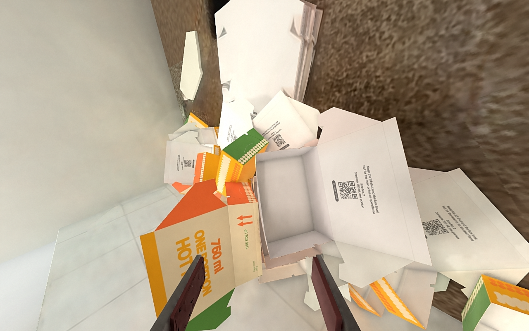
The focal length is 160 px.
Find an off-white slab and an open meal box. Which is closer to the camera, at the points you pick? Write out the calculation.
Off-white slab: pixel (192, 81), depth ~ 69.1 cm
Open meal box: pixel (304, 186), depth ~ 33.8 cm
Comparison: 33.8 < 69.1
Closer: open meal box
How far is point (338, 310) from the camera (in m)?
0.087
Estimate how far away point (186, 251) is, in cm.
24.3
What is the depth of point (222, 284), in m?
0.291
